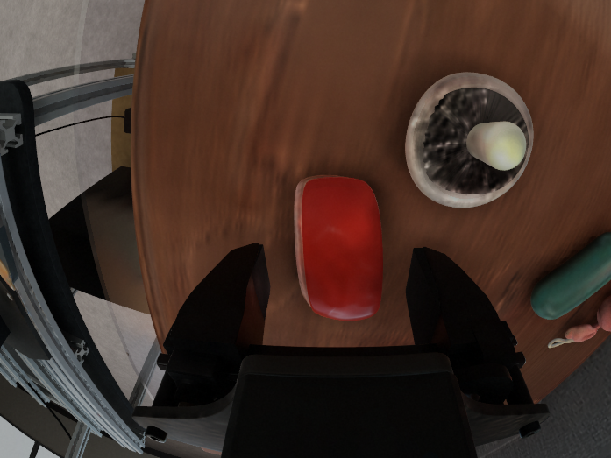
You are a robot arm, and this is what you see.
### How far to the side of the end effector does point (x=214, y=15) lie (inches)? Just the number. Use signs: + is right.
-1.7

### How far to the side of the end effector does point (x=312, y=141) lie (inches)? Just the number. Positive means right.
-0.4

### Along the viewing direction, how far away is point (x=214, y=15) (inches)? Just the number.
2.8

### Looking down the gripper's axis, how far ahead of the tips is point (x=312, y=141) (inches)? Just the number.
1.0

